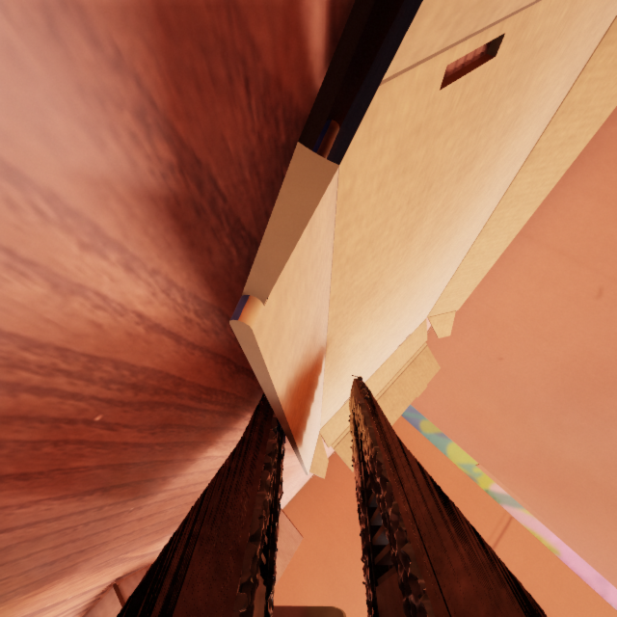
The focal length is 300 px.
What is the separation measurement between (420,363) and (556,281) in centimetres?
16.5

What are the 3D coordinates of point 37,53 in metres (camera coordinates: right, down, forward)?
(-0.023, -0.021, 0.025)

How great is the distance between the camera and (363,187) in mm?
69

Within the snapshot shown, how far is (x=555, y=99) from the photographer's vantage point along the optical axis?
0.15m

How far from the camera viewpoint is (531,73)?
0.329 feet

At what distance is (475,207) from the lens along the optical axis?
0.17 m

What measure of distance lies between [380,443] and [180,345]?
0.06 meters

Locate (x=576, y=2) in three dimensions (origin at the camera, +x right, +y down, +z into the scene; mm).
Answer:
(80, -92, 90)

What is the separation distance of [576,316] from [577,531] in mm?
638

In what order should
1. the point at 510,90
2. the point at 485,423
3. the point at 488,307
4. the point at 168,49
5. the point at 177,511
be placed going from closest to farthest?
the point at 168,49
the point at 510,90
the point at 177,511
the point at 488,307
the point at 485,423

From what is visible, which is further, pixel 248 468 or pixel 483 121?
pixel 483 121

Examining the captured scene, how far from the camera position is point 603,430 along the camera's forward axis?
0.40 meters

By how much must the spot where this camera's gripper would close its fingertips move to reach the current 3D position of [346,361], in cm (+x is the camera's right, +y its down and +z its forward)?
(1.9, 0.0, 6.1)

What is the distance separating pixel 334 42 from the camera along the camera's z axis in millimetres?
44

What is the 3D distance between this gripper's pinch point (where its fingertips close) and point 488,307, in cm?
37.3

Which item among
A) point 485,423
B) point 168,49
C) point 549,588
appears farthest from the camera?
point 549,588

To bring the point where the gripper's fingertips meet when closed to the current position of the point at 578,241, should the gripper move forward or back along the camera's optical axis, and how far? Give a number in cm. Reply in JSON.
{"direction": "forward", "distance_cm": 15.4}

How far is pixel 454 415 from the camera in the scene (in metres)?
0.71

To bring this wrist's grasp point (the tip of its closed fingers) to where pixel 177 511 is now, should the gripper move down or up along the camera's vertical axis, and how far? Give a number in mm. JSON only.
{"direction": "down", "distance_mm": 60}

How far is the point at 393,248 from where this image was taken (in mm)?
111

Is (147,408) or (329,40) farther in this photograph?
(147,408)

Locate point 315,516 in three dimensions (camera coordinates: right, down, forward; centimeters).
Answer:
(2.0, 56.8, 81.9)

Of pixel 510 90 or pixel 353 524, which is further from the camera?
pixel 353 524

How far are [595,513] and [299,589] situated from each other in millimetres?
669

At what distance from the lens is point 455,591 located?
0.173 ft

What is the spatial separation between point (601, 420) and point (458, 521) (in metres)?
0.49

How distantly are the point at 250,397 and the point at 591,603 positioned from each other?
3.649 feet
